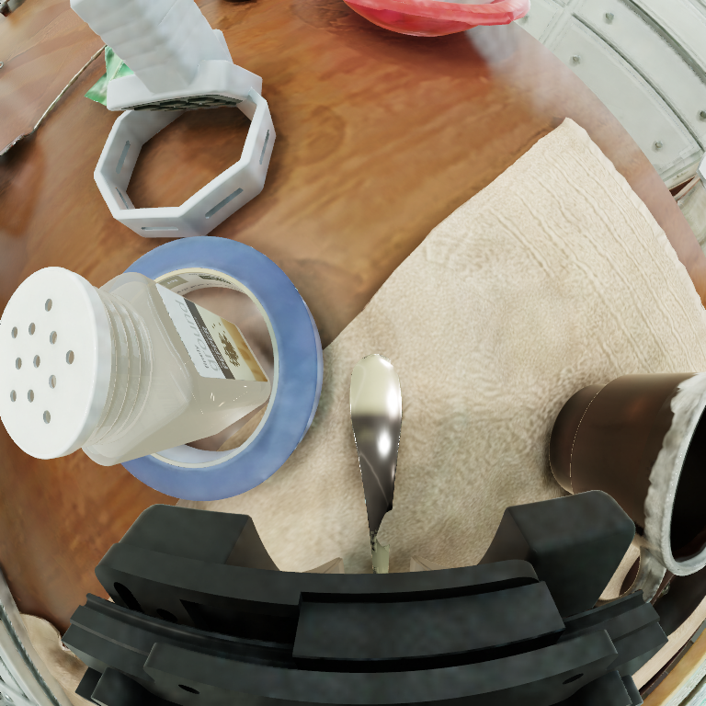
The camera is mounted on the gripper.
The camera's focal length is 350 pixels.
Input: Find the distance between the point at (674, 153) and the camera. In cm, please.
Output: Roughly 73.0 cm
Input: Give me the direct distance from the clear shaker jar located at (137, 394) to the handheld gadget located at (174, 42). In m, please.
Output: Roughly 0.122 m
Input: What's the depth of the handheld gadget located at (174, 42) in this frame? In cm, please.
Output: Roughly 7.7 cm
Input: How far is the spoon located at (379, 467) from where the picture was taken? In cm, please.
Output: Roughly 14.0 cm
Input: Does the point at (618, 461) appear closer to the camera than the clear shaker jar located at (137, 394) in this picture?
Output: No
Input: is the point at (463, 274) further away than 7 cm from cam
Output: Yes
